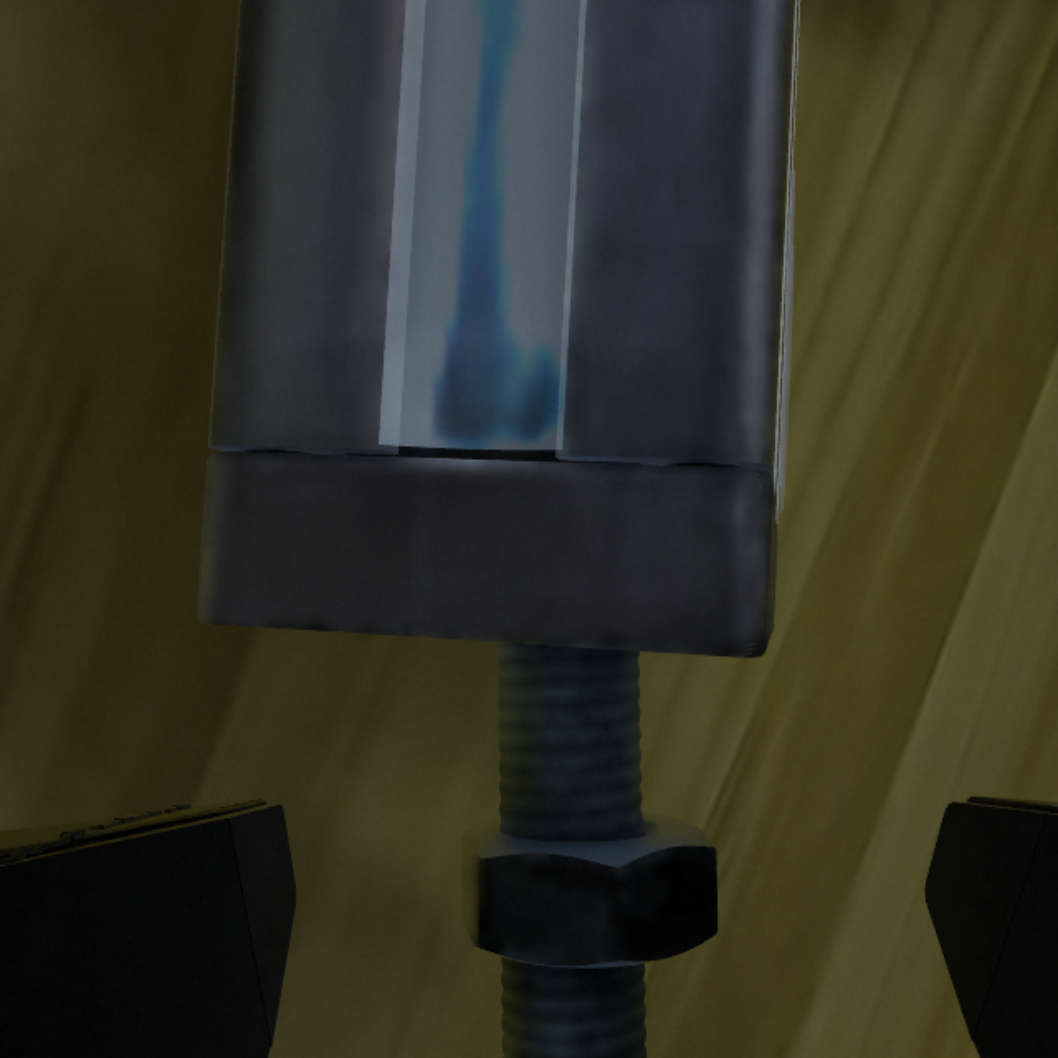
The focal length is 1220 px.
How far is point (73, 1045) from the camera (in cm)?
5.8
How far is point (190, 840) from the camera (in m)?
0.075
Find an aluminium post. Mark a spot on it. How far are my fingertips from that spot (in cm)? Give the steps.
Where the fingertips would meet: at (612, 782), depth ≈ 10.1 cm
Aluminium post: at (417, 202), depth ≈ 6.1 cm
Forward = object depth - fingertip depth = 6.1 - 10.1 = -4.0 cm
Right of the fingertips ≈ -1.3 cm
Down from the fingertips ≈ -3.8 cm
Total distance = √(forward² + right² + down²) = √((-4.0)² + (-1.3)² + (-3.8)²) = 5.7 cm
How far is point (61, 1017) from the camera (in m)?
0.057
